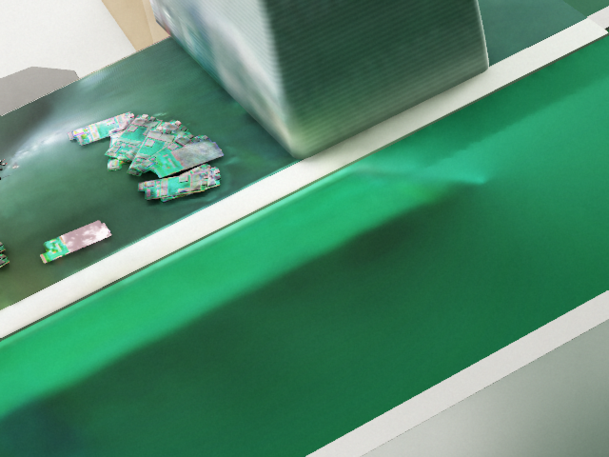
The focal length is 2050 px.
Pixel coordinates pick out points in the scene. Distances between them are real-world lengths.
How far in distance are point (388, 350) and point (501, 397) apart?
0.160m

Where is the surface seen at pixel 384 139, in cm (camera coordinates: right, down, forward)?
(10.3, -11.4, 264.0)

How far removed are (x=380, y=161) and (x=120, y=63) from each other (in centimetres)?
46.9

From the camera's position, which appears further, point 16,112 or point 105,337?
point 16,112

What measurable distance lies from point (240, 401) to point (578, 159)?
1.791 ft

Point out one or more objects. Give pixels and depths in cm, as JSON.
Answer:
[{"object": "circuit board", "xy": [141, 130], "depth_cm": 273.9}]

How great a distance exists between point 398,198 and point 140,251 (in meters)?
0.328

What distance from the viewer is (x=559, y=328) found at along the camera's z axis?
231.5 centimetres

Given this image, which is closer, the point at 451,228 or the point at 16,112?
the point at 451,228

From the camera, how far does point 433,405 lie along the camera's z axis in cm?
225.8

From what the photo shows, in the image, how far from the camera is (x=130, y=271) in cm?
252.7

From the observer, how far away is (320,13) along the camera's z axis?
2.527m

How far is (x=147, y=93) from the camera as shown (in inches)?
110.79

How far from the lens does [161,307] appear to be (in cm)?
247.2

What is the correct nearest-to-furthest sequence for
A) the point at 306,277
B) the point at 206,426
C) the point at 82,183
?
the point at 206,426 → the point at 306,277 → the point at 82,183

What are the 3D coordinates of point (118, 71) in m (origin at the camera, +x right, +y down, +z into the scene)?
(-0.260, -0.219, 2.868)

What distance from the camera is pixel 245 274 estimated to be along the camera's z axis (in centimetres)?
249.1

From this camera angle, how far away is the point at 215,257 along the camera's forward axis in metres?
2.526
